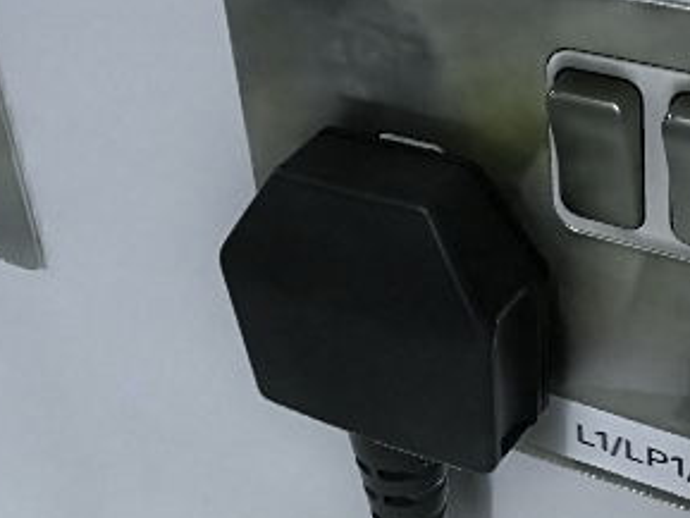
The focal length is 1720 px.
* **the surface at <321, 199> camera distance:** 10in
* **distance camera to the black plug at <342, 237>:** 10in
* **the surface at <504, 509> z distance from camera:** 12in
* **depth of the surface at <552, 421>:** 11in
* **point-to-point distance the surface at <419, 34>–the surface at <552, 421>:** 3in
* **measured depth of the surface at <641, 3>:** 9in
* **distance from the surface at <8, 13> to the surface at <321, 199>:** 3in
